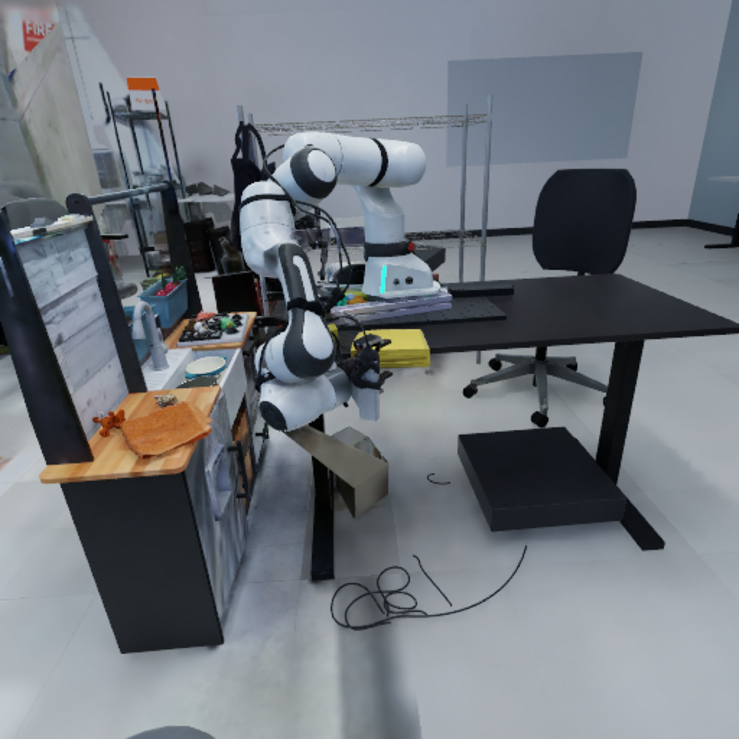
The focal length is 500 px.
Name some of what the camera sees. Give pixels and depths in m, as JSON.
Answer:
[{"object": "orange towel", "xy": [149, 432], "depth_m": 1.128}, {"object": "carton", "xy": [358, 488], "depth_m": 1.679}, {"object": "gray faucet spout", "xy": [140, 334], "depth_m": 1.371}, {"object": "kitchen cabinet", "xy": [227, 527], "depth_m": 1.364}, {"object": "stove", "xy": [192, 341], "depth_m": 1.692}]

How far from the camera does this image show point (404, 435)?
2.202m

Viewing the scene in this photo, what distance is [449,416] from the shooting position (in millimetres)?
2338

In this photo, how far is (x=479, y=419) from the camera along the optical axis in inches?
90.58

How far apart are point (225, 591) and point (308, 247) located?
1728mm

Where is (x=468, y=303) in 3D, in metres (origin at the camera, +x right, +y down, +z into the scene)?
(0.291, -0.193, 1.461)

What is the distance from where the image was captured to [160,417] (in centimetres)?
117.6

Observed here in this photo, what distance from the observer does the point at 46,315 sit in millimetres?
1018

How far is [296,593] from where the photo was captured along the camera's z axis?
4.698 ft

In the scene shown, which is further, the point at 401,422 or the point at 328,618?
the point at 401,422

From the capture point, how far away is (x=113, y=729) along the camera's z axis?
1.111m

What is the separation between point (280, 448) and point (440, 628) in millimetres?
1074

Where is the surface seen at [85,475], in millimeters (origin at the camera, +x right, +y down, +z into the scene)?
(-576, 216, 1010)

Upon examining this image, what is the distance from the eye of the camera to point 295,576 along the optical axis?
4.892ft

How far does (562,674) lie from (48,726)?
118.7cm

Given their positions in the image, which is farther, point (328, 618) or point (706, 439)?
point (706, 439)

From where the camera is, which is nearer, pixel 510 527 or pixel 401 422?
pixel 510 527

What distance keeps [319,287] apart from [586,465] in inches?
42.18
